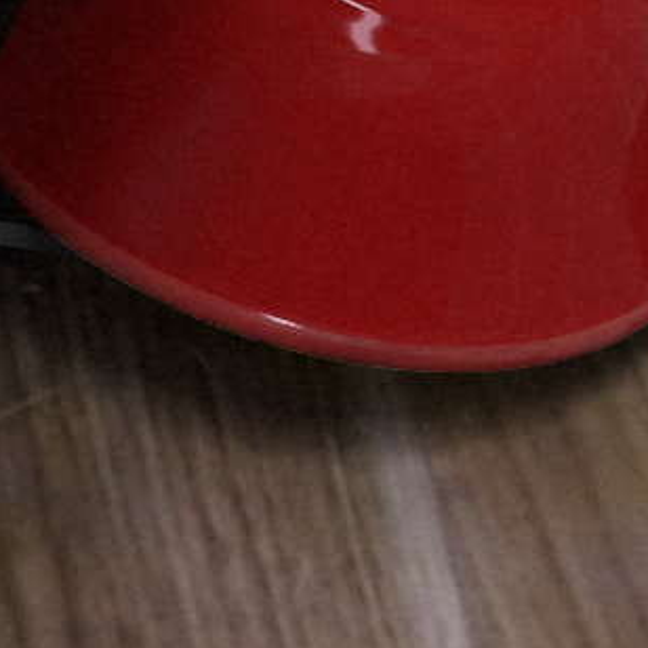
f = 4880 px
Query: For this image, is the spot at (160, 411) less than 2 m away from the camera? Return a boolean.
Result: True
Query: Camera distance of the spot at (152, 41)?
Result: About 0.874 m.
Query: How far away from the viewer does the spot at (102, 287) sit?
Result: About 0.930 m.
